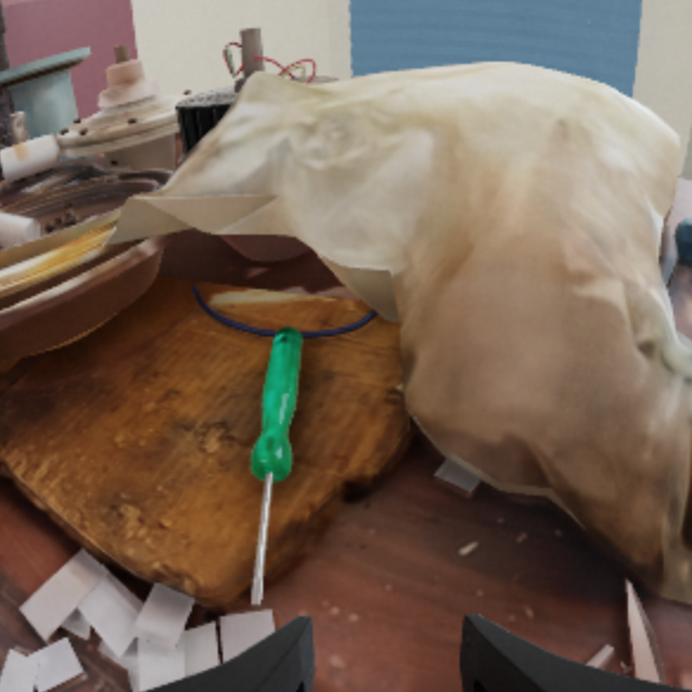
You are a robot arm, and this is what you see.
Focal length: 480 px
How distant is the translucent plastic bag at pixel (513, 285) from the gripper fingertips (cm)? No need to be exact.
The gap is 12 cm.
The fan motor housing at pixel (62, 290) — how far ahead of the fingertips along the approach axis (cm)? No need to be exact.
Roughly 9 cm ahead of the tips.
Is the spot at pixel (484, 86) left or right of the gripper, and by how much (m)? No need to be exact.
Something like 0.05 m right.
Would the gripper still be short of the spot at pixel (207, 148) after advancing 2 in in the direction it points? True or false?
True
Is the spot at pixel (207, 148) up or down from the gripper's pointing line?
Shift up.
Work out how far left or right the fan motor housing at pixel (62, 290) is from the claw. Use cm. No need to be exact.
Looks like 14 cm left.
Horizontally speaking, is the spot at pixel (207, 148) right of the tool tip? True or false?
False
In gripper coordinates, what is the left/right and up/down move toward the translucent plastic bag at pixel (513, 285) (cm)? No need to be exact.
Move 5 cm right and 8 cm up.
